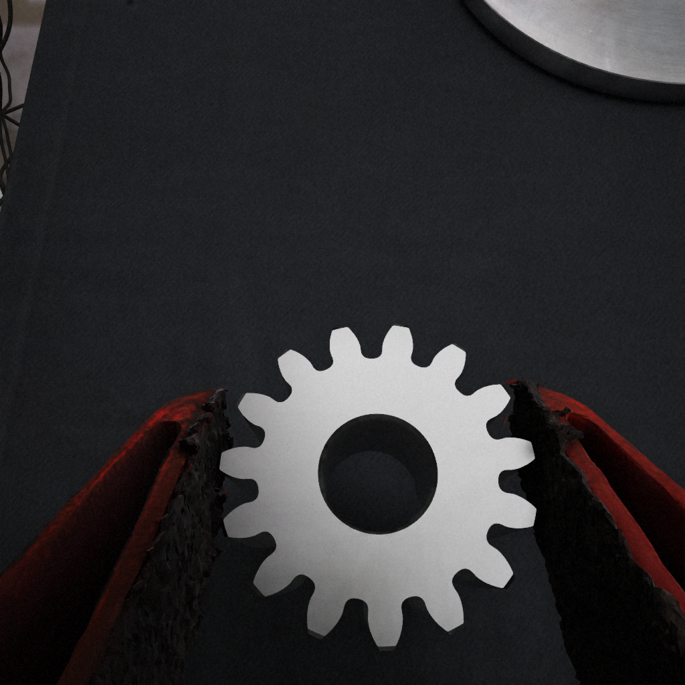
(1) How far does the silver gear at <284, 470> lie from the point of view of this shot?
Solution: approx. 0.086 meters
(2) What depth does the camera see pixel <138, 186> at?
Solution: approx. 0.189 meters
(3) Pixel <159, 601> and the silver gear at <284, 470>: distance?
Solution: approx. 0.026 meters
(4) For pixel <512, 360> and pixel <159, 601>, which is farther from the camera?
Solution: pixel <512, 360>
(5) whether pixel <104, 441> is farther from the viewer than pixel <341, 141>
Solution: no
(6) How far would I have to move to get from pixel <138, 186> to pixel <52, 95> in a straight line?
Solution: approx. 0.043 meters
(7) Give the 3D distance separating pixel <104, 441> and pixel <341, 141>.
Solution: approx. 0.106 meters
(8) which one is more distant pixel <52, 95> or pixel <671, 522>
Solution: pixel <52, 95>
